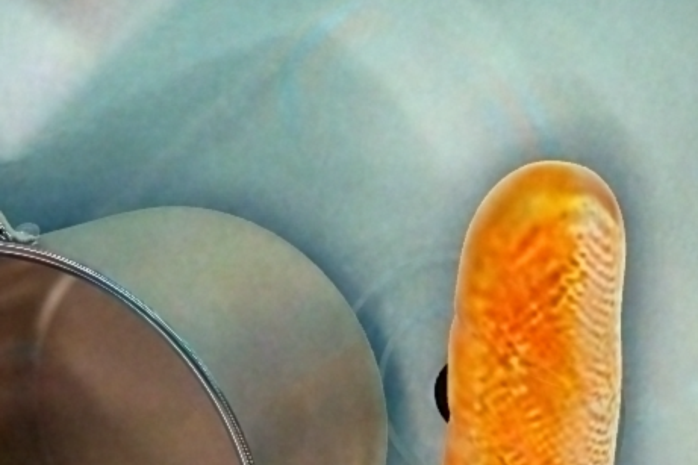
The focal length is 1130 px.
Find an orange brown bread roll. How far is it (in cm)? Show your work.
Pixel: (567, 224)
Endpoints: (450, 334), (620, 347)
Span in the image = sqrt((620 - 450)^2 + (347 - 334)^2) = 170 px
Physical span: about 3.2 cm
Depth = focal length * physical span / span in the image = 1130 * 3.2 / 170 = 21.3 cm
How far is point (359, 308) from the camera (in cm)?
24.1
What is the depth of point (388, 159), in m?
0.234
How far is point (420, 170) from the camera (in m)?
0.233
